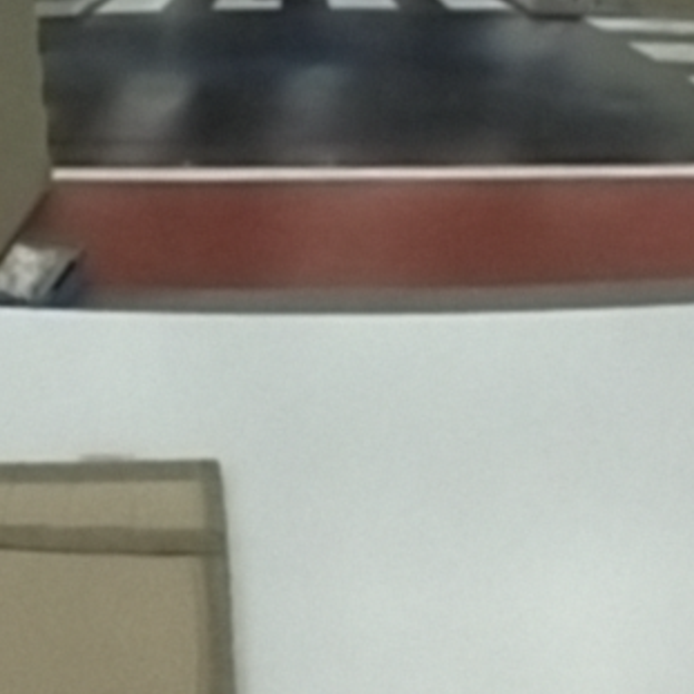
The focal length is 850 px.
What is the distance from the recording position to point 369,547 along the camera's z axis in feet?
1.201

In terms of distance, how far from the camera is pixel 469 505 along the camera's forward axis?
0.390 meters

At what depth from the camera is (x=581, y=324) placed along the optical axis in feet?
1.731

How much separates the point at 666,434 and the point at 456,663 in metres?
0.187

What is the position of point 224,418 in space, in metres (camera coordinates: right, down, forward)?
(-0.063, 0.038, 0.440)

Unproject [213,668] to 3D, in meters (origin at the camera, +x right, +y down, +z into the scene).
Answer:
(-0.046, 0.121, 0.302)

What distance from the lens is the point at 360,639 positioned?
323mm

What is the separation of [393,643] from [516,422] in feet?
0.520

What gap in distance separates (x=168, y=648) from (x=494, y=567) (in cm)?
13.8

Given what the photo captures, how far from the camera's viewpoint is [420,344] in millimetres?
507

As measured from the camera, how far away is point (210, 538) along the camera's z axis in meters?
0.358

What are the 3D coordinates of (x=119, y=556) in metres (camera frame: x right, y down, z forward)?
(-0.092, 0.091, 0.345)

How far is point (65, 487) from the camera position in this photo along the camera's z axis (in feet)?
1.249

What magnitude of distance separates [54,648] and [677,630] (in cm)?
24.1

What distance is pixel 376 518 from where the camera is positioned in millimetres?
382

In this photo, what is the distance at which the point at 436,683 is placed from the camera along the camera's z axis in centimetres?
30.5

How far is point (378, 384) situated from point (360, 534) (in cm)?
11.7
